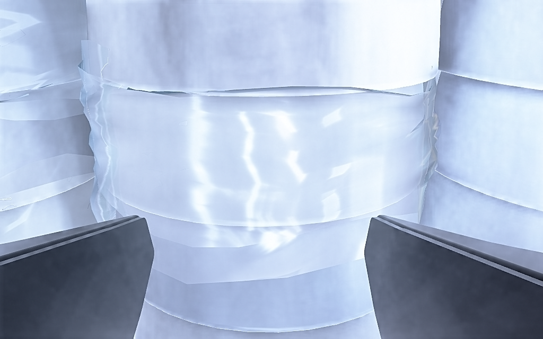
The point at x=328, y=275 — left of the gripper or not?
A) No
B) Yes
A
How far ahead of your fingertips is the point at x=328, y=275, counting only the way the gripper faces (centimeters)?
1.9 centimetres
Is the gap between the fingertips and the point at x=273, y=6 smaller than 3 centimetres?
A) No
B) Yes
A
